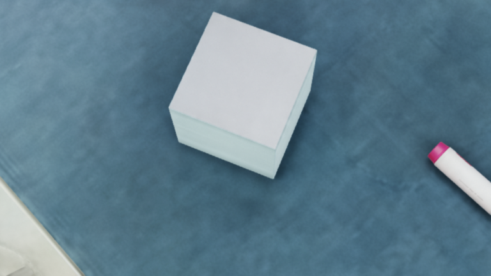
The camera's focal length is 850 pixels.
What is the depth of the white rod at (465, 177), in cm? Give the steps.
Actual span ≈ 1.5 cm
Edges: (458, 186), (474, 168)
Apparent span = sqrt((474 - 458)^2 + (186 - 168)^2) = 24 px
Distance from the camera = focal length * actual span / apparent span = 850 * 1.5 / 24 = 53.1 cm
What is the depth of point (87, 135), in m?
0.580
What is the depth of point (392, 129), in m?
0.579
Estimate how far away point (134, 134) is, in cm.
58.0
